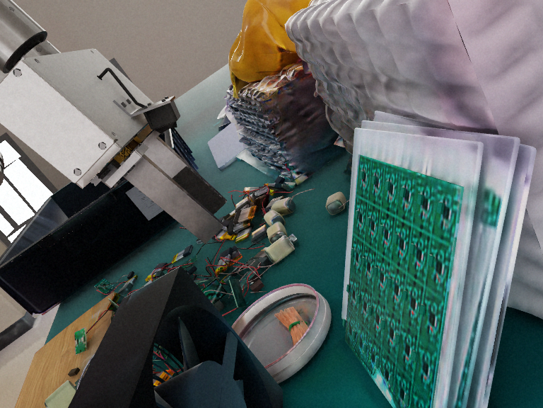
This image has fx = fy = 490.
What is the distance between the camera and the black fan @ (x=198, y=337)?
Answer:
306 mm
I need to know which is nearer the camera, the white sheets @ (x=494, y=179) or the surface at (x=270, y=372).
Answer:
The white sheets @ (x=494, y=179)
At what distance from the camera does the surface at (x=468, y=224) appear?
Answer:
200 mm
Find the depth of the surface at (x=272, y=228).
Answer:
528 mm
Determine whether the surface at (x=256, y=189) or the surface at (x=42, y=250) is closer to the camera.
Answer:
The surface at (x=256, y=189)
